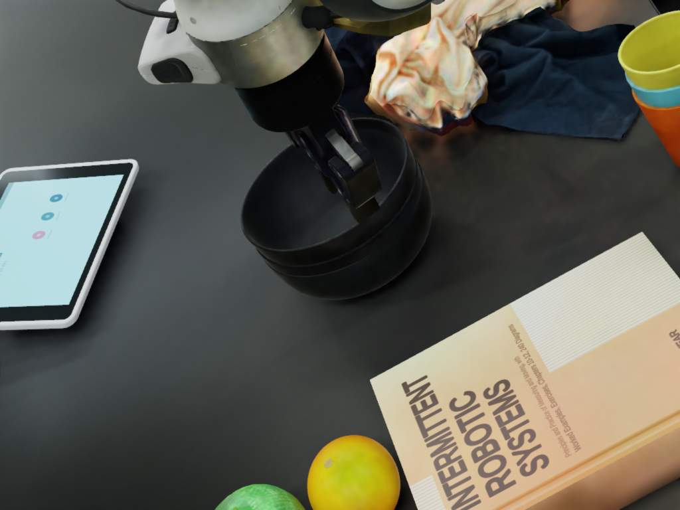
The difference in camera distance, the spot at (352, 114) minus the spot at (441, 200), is 18 cm.
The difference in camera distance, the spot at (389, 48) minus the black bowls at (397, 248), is 16 cm.
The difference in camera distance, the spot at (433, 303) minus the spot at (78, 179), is -37 cm.
